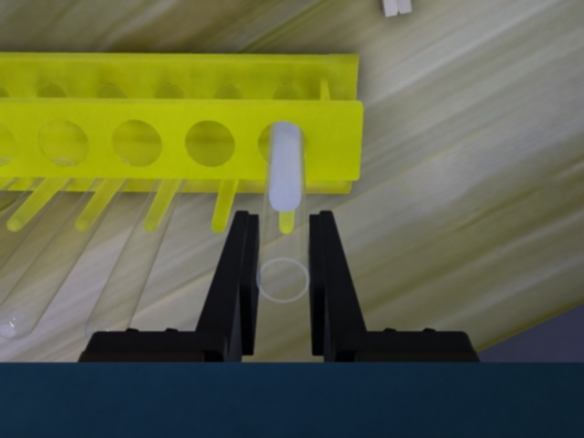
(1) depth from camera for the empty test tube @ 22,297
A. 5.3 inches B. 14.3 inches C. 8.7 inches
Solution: C
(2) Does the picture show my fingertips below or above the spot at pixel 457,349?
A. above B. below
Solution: A
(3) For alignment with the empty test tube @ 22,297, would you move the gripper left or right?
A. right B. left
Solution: B
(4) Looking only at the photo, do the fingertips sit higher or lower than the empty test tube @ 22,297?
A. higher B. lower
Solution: A
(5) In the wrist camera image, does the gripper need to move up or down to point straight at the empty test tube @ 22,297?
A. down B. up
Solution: A
